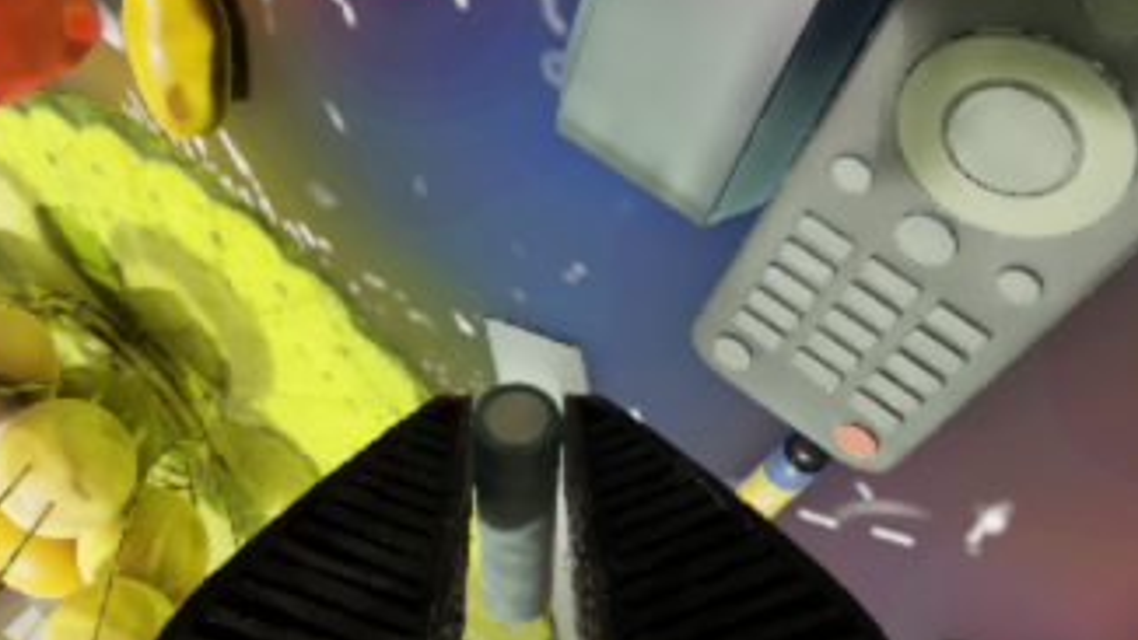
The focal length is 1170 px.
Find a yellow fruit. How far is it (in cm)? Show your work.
Position in the image: (64, 463)
Edges: (63, 398), (63, 537)
Size in the image = 537 − 398 = 139 px
True size ≈ 4.7 cm
Distance from the camera = focal length × true size / size in the image = 1170 × 4.7 / 139 = 39.6 cm
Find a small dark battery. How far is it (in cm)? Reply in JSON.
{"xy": [530, 533], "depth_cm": 14.3}
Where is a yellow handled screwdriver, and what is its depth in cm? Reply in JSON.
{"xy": [169, 12], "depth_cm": 27.7}
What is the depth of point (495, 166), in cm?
27.0
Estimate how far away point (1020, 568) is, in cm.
25.2
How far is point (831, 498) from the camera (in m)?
0.27
